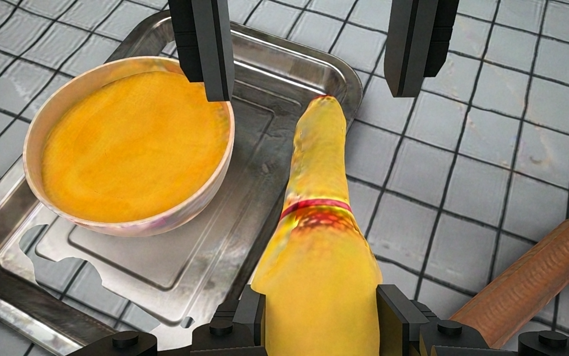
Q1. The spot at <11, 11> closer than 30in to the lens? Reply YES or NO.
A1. YES

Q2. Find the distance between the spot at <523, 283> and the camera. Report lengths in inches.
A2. 9.7in

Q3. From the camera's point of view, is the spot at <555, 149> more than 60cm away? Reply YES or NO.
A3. NO

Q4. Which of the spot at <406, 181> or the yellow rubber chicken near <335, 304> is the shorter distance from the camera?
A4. The yellow rubber chicken near <335, 304>

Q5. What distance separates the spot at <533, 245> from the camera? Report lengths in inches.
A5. 11.1in

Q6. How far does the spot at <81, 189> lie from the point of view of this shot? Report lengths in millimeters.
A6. 250mm

